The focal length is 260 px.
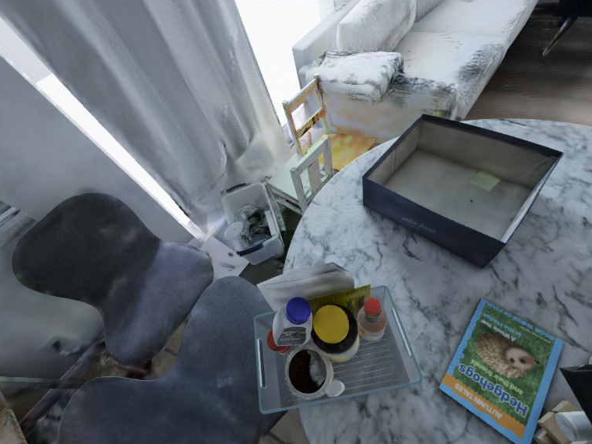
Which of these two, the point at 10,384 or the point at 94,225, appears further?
the point at 10,384

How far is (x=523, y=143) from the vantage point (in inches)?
22.84

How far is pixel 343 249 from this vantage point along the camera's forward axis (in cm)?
65.0

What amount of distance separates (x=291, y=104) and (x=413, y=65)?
0.894 metres

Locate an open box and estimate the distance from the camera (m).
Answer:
(488, 193), 0.647 m

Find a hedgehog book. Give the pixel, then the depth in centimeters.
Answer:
[494,344], 47.3 centimeters

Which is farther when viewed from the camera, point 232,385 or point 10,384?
point 10,384

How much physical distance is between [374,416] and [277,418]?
1.285ft

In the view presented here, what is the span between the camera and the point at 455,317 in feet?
1.698

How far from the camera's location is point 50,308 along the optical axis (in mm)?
1143

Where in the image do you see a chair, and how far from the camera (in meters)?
(148, 308), 1.009 meters

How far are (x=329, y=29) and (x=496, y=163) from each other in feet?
4.836

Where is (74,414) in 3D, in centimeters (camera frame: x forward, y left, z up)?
(55.5, 47.3, -41.0)

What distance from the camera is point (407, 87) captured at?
1.281 meters

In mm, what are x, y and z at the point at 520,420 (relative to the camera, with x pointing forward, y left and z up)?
(413, -357, -315)

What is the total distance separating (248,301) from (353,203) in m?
0.530

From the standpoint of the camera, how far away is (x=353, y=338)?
41.6cm

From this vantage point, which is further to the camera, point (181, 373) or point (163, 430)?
point (181, 373)

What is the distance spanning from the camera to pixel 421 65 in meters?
1.611

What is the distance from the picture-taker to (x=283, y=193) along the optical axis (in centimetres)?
143.3
